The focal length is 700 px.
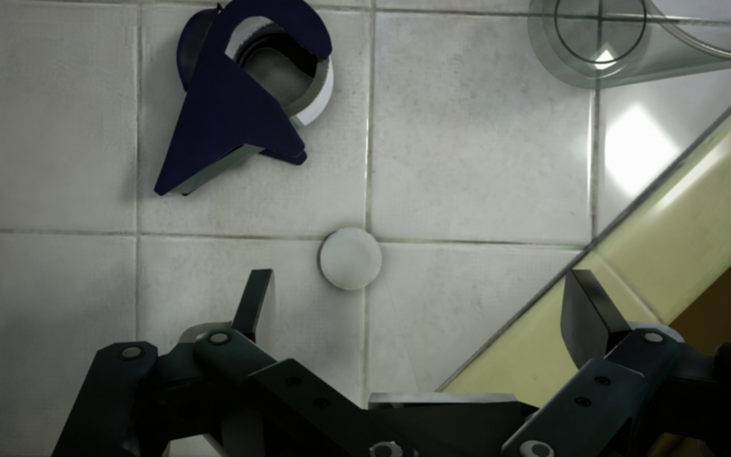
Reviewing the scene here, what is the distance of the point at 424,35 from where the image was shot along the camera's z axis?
33.3cm

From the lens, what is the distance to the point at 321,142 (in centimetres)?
33.4

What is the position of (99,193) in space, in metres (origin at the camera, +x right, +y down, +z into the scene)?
(-0.126, -0.016, 0.331)

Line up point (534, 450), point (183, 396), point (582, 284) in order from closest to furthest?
1. point (534, 450)
2. point (183, 396)
3. point (582, 284)

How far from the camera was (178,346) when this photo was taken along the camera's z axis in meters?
0.167

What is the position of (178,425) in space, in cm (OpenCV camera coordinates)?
(-4.2, 4.4, 15.8)

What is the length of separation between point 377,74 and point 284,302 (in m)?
0.118

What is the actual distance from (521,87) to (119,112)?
0.628 ft

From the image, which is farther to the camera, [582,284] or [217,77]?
[217,77]

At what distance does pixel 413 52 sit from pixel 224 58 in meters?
0.100

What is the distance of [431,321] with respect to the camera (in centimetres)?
34.0

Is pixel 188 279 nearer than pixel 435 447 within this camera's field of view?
No

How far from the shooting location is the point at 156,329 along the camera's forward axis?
33.5 centimetres

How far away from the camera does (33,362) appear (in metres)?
0.334

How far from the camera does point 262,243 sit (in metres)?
0.335

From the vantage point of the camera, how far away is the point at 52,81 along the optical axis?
1.077 feet

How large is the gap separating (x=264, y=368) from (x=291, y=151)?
14.5 centimetres
